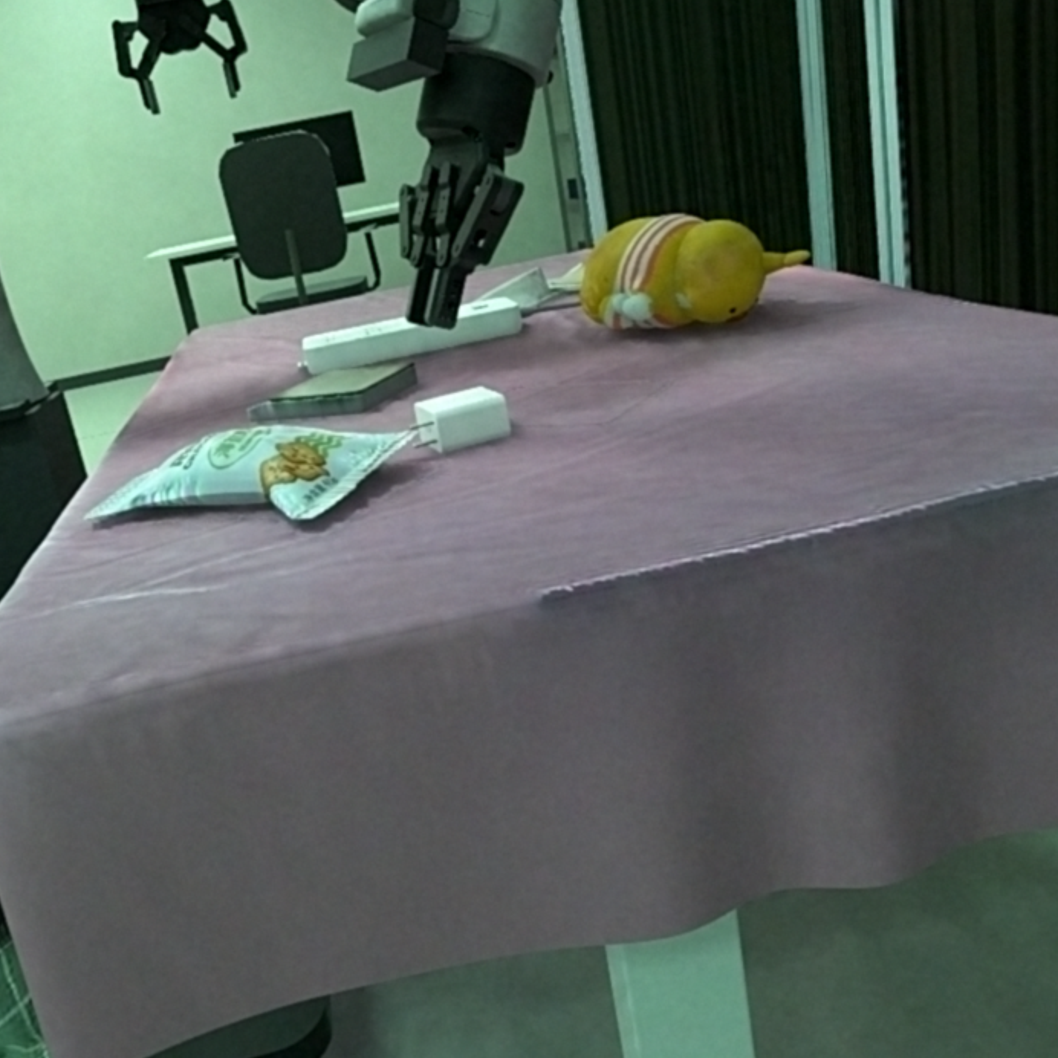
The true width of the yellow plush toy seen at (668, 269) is 9.8 centimeters.
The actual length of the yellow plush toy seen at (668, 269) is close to 18.7 centimeters.
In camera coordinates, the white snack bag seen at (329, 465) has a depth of 66.1 centimeters.
